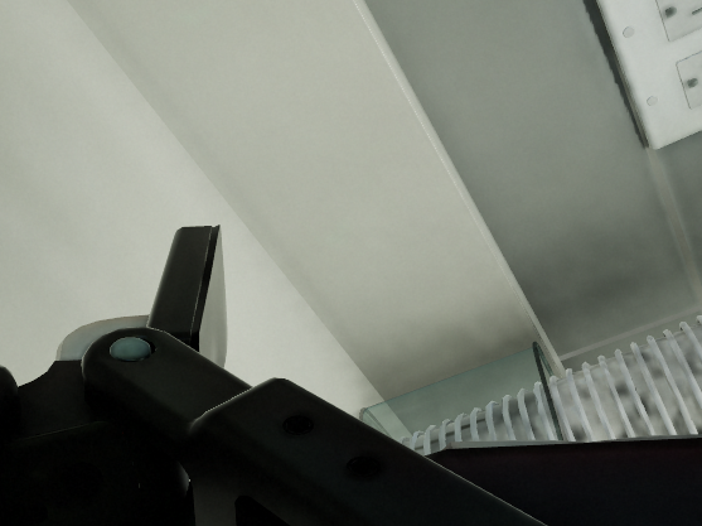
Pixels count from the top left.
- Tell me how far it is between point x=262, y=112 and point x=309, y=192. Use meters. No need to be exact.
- 0.05 meters or so.
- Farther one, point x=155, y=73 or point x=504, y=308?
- That would be point x=504, y=308.
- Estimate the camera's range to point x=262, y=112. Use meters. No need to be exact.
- 0.45 meters, roughly.
